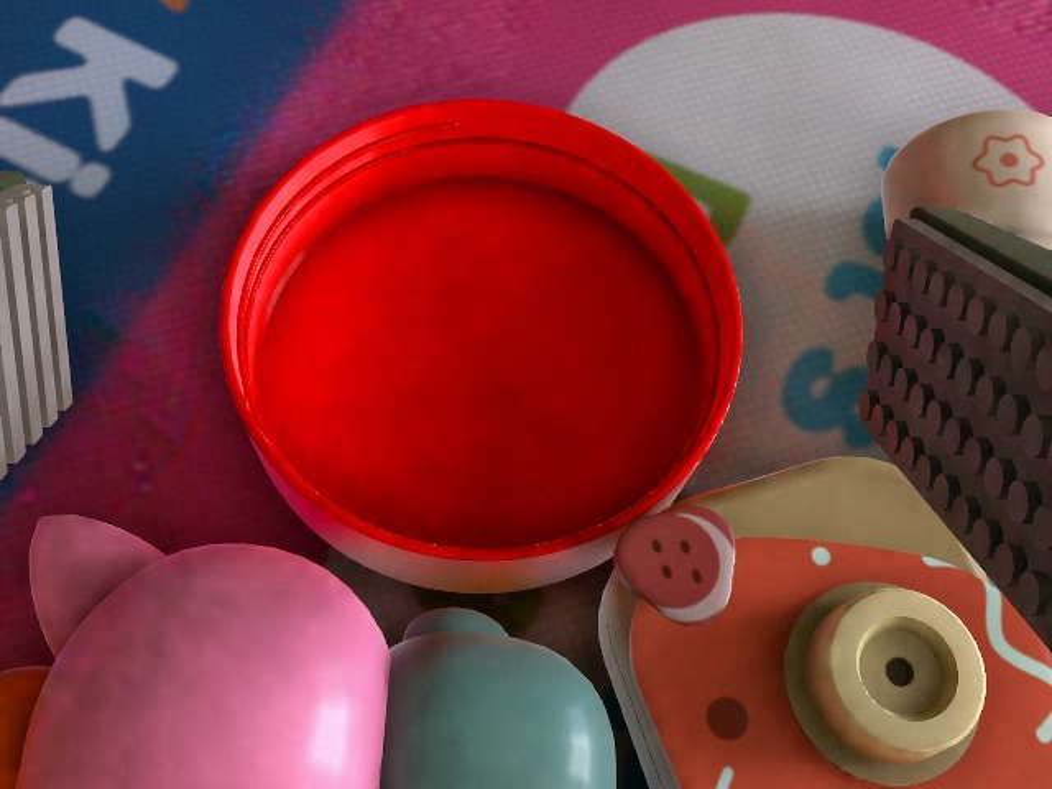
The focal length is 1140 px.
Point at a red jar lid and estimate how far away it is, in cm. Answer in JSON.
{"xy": [516, 431], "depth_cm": 15.2}
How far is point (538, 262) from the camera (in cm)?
16.3
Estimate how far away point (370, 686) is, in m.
0.108
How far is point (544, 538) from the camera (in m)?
0.146
